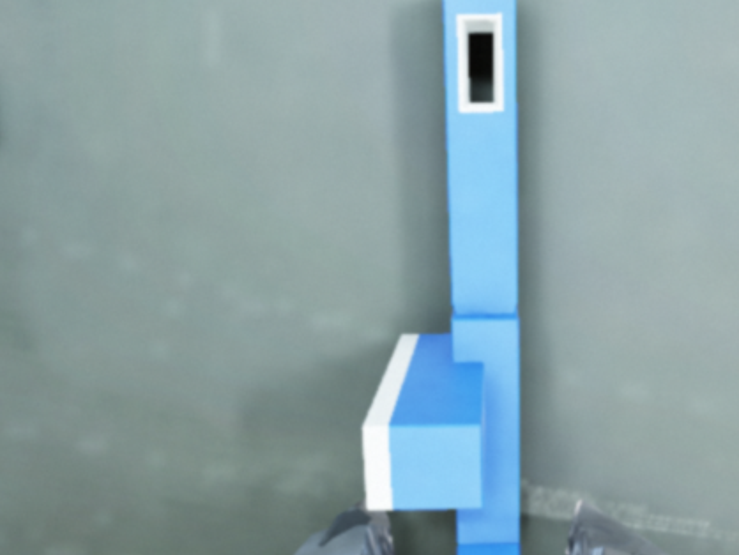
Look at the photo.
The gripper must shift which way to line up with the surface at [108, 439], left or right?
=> left
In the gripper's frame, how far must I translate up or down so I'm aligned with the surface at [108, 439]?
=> up 0.013 m
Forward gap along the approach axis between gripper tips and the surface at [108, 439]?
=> approximately 0.019 m
